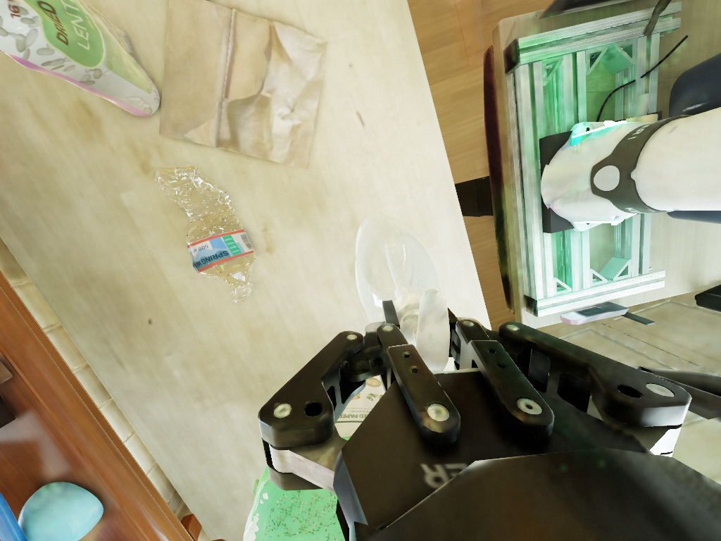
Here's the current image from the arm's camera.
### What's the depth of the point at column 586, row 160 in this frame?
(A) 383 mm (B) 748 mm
A

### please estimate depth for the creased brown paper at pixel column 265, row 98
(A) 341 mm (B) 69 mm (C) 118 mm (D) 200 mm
A

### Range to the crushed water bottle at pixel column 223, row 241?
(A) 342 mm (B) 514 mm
A

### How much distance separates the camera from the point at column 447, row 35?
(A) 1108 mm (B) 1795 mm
A

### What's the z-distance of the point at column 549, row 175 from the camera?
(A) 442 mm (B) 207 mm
A

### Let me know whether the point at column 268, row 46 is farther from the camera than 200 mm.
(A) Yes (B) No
A

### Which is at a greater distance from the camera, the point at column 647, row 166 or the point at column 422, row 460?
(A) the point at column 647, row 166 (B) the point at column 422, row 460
A

